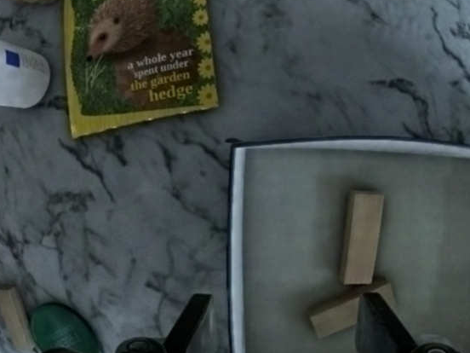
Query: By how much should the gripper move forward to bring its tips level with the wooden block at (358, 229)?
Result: roughly 0.144m
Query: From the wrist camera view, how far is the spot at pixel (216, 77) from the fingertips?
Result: roughly 0.198m
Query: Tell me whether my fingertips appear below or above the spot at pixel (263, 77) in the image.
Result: below
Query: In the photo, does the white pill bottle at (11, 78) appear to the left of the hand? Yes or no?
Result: yes
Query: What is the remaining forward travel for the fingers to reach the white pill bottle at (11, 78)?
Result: roughly 0.085m
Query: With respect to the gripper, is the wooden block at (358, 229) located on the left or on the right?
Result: right
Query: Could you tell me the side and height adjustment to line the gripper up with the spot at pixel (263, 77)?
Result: left by 0.013m and up by 0.119m
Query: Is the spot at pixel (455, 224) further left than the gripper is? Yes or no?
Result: no
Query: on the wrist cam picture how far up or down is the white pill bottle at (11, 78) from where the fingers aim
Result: up by 0.125m
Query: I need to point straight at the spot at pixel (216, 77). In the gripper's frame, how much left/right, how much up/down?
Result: left by 0.049m and up by 0.120m
